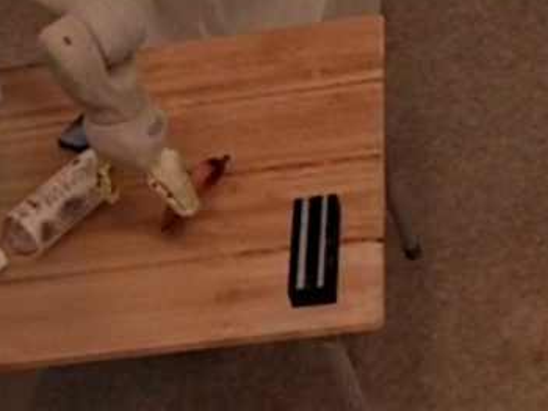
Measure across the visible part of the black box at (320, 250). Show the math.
Actual size ≈ 5.9 cm
Edges: (291, 249), (339, 252)
Size in the image = sqrt((339 - 291)^2 + (252 - 249)^2) = 48 px
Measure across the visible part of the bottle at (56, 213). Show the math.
Actual size ≈ 6.4 cm
Edges: (37, 189), (68, 228)
Size in the image = sqrt((68 - 37)^2 + (228 - 189)^2) = 50 px
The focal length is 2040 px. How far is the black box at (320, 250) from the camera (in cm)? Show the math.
Distance from the camera = focal length * actual size / size in the image = 2040 * 5.9 / 48 = 250.8 cm
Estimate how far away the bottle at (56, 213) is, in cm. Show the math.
Distance from the camera = focal length * actual size / size in the image = 2040 * 6.4 / 50 = 261.1 cm
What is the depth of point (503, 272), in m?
3.063
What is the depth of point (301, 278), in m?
2.458
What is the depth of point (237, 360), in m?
3.064
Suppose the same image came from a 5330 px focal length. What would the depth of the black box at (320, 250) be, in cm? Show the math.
Distance from the camera = focal length * actual size / size in the image = 5330 * 5.9 / 48 = 655.1 cm
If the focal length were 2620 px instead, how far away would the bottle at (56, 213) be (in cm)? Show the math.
Distance from the camera = focal length * actual size / size in the image = 2620 * 6.4 / 50 = 335.4 cm
